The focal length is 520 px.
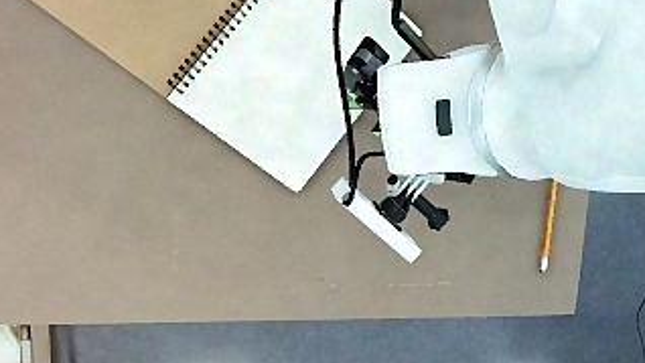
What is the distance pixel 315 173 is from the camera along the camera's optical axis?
0.56 metres

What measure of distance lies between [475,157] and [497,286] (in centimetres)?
32.3

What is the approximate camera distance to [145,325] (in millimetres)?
1461

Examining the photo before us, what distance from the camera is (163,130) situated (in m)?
0.56

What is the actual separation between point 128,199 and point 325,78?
21.5 centimetres

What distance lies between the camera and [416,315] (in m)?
0.57

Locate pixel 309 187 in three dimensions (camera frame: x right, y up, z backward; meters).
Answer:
(-0.003, -0.009, -0.563)

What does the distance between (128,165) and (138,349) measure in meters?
1.05

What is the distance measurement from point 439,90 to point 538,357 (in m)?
1.52

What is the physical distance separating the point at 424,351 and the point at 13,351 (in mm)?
963

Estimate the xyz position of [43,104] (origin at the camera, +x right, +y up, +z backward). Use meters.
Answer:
(-0.221, 0.059, -0.549)

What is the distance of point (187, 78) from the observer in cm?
54.6

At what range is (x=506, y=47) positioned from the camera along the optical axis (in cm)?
25.8

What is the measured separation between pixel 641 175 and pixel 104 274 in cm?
49.0

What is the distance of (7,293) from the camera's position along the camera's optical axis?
1.817 feet

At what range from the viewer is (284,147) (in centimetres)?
55.3

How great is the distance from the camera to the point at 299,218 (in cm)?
56.4

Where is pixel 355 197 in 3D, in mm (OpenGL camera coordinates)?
(27, -12, -355)
